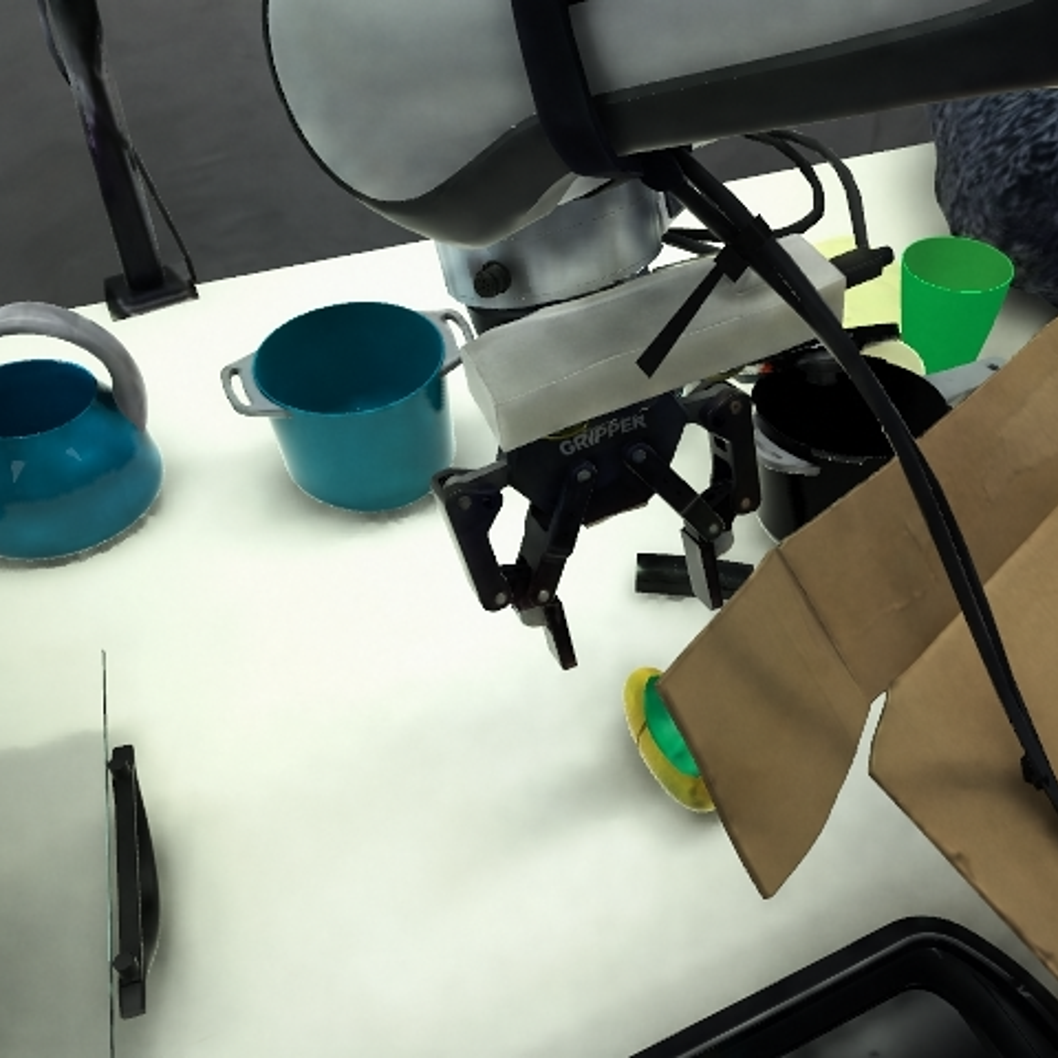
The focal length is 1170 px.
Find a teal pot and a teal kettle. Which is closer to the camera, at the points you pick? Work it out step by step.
Teal pot: pixel (371, 362), depth ≈ 77.1 cm
Teal kettle: pixel (31, 439), depth ≈ 64.8 cm
Compare the depths: 64.8 < 77.1
Answer: teal kettle
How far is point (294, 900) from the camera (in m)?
0.53
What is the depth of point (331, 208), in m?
1.17
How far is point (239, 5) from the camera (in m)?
1.02
